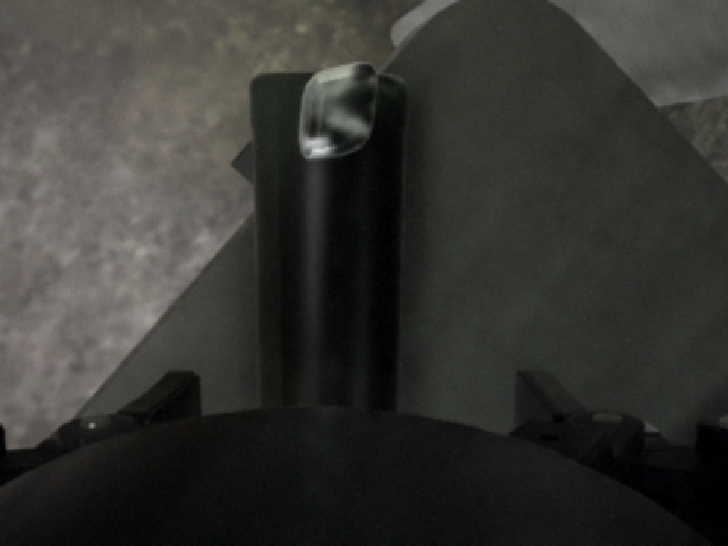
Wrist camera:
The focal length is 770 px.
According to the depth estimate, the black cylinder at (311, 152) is 16.4 cm from the camera.
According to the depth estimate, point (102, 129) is 112.2 cm from the camera.
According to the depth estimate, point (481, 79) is 22.2 cm from the camera.
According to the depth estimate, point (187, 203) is 116.1 cm from the camera.
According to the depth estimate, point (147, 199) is 115.2 cm from the camera.
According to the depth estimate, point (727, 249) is 24.4 cm from the camera.
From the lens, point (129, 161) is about 113.7 cm away.
